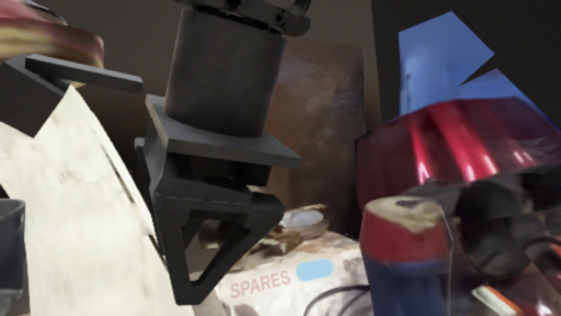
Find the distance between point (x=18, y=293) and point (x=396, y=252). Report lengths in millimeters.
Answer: 241
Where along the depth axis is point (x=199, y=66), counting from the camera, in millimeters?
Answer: 181
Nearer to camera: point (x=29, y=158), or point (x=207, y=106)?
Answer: point (x=207, y=106)
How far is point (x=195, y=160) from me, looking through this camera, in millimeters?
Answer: 246
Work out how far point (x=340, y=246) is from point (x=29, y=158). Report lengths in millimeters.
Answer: 300
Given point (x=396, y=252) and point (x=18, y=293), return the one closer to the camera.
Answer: point (x=18, y=293)
